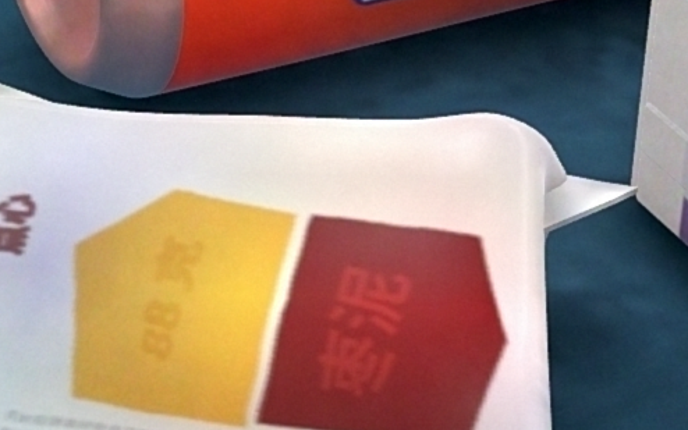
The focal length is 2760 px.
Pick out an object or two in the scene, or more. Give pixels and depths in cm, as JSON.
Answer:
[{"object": "white packet", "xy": [184, 343], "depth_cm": 33.2}]

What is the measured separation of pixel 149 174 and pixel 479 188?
0.043m

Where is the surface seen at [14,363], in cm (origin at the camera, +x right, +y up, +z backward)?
(-3.9, -1.7, -32.4)

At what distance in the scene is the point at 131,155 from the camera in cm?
36.5

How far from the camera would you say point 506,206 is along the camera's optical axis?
1.172ft

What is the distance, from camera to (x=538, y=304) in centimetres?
34.6

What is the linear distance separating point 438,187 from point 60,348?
0.193 ft

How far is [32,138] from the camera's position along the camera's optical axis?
366 millimetres

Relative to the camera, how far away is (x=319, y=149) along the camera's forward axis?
36.7cm

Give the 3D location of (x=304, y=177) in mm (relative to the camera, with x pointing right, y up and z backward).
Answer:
(-5, 5, -362)

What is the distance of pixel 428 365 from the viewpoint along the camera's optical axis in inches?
13.05

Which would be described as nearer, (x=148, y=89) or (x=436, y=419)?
(x=436, y=419)

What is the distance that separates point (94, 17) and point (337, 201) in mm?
78

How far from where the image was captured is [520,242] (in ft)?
1.158

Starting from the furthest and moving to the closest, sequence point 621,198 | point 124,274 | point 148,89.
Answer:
point 148,89 → point 621,198 → point 124,274

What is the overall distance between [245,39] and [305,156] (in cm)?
4.9

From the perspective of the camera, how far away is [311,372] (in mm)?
329

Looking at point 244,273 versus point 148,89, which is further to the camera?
point 148,89
